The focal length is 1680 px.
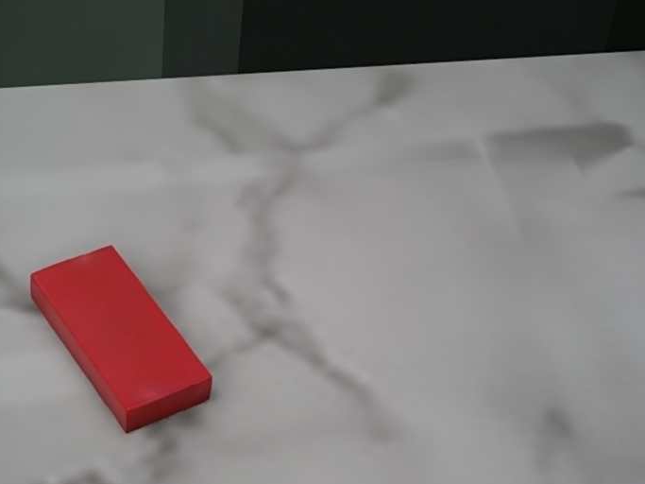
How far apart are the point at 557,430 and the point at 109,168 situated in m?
0.120

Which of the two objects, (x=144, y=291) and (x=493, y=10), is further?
(x=493, y=10)

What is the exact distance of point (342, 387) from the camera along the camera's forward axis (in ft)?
1.132

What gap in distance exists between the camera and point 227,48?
1.999 feet

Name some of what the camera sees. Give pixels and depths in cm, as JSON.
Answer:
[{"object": "red block", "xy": [109, 300], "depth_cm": 34.6}]

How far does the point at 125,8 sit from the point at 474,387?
1.382m

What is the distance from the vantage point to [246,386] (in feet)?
1.124

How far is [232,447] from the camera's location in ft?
1.085

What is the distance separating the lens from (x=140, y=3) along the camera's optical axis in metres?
1.694

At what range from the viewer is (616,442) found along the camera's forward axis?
34.1 centimetres

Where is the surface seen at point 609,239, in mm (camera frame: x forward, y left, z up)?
(386, -66, 1)

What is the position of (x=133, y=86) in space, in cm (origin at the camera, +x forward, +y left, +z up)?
(41.0, 4.6, 3.8)

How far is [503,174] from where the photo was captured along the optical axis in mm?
399

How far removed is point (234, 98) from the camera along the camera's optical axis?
0.410 meters

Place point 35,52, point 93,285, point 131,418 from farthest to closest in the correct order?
point 35,52, point 93,285, point 131,418

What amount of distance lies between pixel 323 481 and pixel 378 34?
29.7 cm

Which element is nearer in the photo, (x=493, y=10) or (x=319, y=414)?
(x=319, y=414)

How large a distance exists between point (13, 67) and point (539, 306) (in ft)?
4.235
